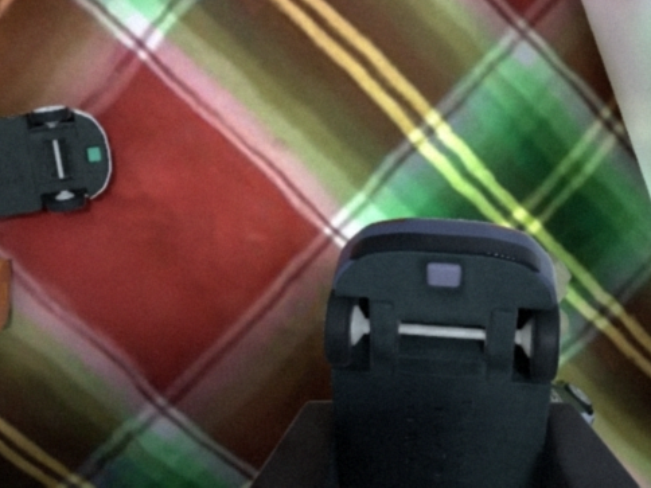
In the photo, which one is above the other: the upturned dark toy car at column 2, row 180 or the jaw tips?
The upturned dark toy car at column 2, row 180.
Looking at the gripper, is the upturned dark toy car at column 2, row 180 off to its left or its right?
Left.
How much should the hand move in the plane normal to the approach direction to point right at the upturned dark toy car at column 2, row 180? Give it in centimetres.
10.8 cm left; 3.1 cm down.
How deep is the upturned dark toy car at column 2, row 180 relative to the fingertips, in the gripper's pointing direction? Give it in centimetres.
11.9 cm.
